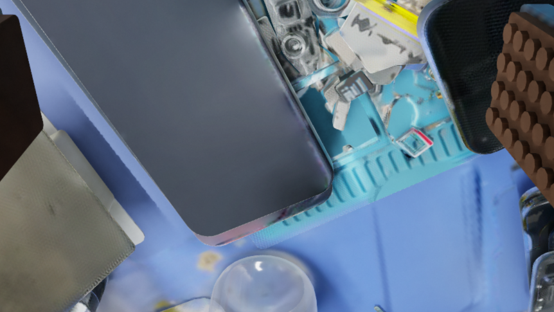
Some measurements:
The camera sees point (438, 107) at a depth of 24.5 centimeters.
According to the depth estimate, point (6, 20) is 8.0 centimeters from the camera.
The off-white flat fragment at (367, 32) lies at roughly 21.7 centimeters from the camera.
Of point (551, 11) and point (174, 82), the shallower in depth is point (551, 11).
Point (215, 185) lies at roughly 23.4 centimeters from the camera.
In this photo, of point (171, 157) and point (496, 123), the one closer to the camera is point (496, 123).
